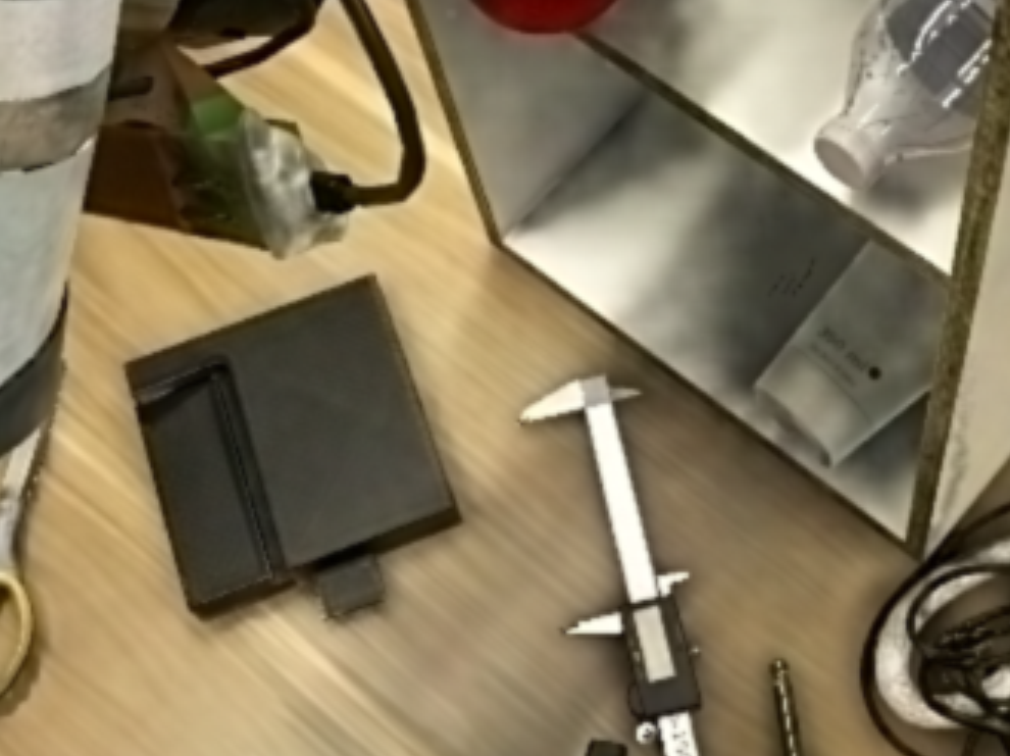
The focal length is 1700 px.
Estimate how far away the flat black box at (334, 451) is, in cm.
89.2
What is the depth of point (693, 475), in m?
0.920
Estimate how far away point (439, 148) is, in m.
1.011
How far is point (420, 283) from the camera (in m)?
0.976
